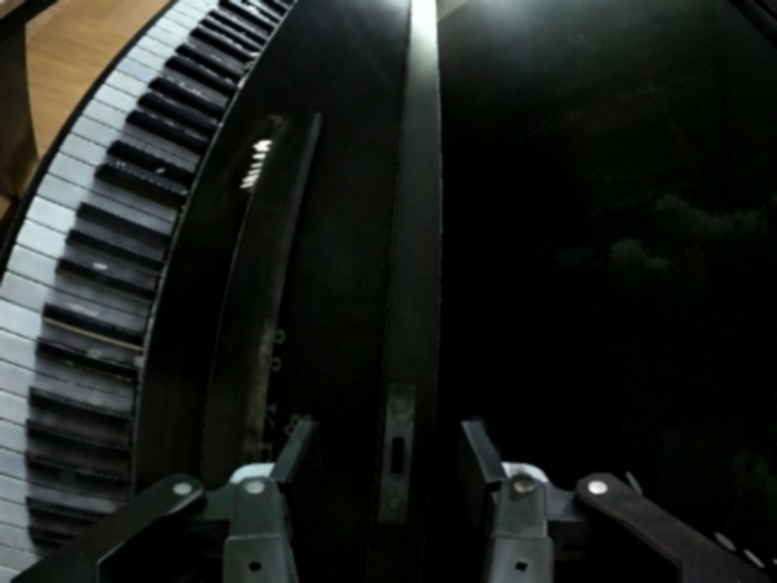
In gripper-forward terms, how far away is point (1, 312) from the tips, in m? around 0.034m
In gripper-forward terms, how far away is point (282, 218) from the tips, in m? around 0.096m
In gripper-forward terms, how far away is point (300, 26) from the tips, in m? around 0.224m
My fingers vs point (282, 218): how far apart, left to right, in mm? left: 67mm
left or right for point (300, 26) left
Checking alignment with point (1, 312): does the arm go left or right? left
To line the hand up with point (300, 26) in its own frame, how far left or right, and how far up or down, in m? left: 0.103m, up: 0.348m
